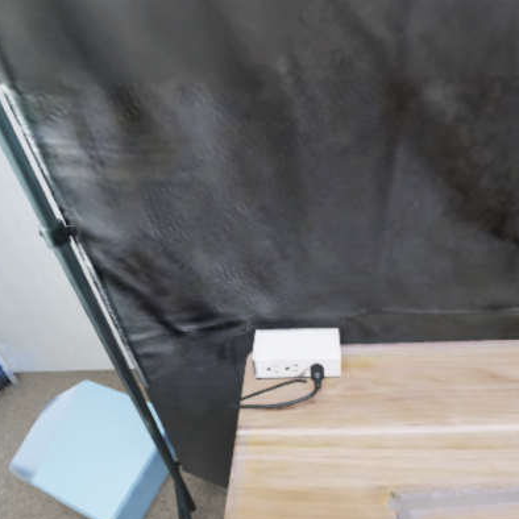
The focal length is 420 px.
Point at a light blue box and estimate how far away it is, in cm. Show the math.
Position in the image: (91, 461)
Edge pixels: (38, 417), (160, 486)
Apparent span = √((160 - 38)² + (486 - 417)²) = 140 px
Physical span ≈ 45.3 cm
Depth = focal length × physical span / apparent span = 420 × 45.3 / 140 = 135.9 cm
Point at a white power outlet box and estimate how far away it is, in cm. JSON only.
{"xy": [269, 349], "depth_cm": 66.7}
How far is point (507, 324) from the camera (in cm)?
71.6
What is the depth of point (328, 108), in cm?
45.7
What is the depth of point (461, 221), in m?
0.56
